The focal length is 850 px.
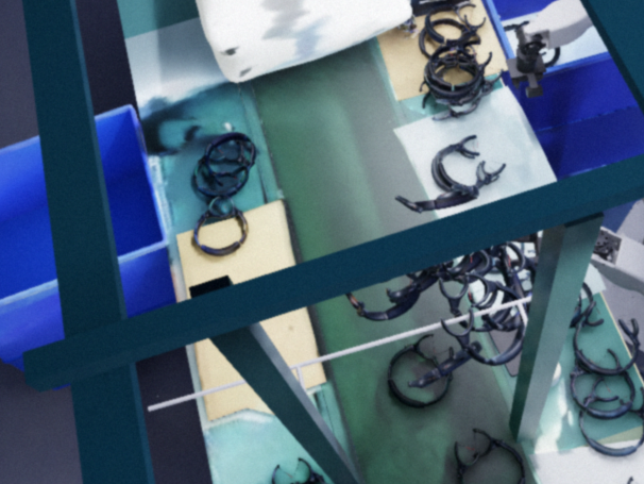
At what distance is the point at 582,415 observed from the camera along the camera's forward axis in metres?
2.098

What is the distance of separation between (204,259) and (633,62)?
160.4 cm

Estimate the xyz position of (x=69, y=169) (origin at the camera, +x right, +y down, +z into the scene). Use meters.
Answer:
(-0.332, -0.096, 1.137)

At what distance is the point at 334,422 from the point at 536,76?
110.0 cm

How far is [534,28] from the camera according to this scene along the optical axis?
7.170 ft

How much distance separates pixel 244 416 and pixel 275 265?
0.425 meters

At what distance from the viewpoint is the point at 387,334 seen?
7.537ft

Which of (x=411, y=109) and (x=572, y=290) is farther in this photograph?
(x=411, y=109)

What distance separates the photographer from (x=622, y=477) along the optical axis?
2.049m

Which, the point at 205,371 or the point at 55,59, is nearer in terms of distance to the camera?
the point at 55,59

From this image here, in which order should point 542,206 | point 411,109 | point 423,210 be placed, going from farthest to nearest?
1. point 411,109
2. point 423,210
3. point 542,206

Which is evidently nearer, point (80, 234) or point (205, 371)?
point (80, 234)

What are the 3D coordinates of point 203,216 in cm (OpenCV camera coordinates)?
(-34.4, -7.6, 249.8)

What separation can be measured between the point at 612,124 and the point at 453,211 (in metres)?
0.916

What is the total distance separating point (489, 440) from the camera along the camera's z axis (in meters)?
2.141

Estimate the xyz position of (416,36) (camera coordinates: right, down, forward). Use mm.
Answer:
(303, -662, 2685)

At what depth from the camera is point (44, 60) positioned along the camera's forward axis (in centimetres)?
122.3

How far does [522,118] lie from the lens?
2.502 metres

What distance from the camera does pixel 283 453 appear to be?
2209 mm

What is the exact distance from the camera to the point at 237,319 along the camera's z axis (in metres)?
0.982

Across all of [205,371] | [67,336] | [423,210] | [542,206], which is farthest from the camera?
[205,371]

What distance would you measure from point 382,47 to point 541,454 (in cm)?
133.8

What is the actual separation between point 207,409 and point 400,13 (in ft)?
4.225
